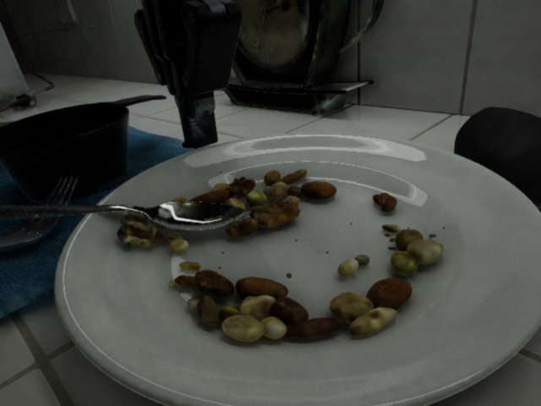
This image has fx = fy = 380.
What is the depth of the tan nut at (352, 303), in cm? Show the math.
Physical span ≈ 1.3 cm
Edges: (334, 315), (365, 296)
Span in the image = √((365 - 334)² + (315 - 296)²) = 36 px
Distance = focal length × physical span / span in the image = 380 × 1.3 / 36 = 13.7 cm
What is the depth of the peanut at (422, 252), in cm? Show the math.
Physical span ≈ 1.3 cm
Edges: (408, 252), (442, 252)
Span in the image = 442 - 408 = 34 px
Distance = focal length × physical span / span in the image = 380 × 1.3 / 34 = 14.5 cm
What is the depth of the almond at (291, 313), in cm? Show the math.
Physical span ≈ 1.3 cm
Edges: (274, 302), (304, 321)
Span in the image = √((304 - 274)² + (321 - 302)²) = 36 px
Distance = focal length × physical span / span in the image = 380 × 1.3 / 36 = 13.7 cm
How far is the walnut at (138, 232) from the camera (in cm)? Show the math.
Physical span ≈ 2.1 cm
Edges: (121, 218), (155, 245)
Span in the image = √((155 - 121)² + (245 - 218)²) = 43 px
Distance = focal length × physical span / span in the image = 380 × 2.1 / 43 = 18.6 cm
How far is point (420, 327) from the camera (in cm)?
12.3
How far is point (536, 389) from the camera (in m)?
0.114
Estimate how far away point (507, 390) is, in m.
0.115
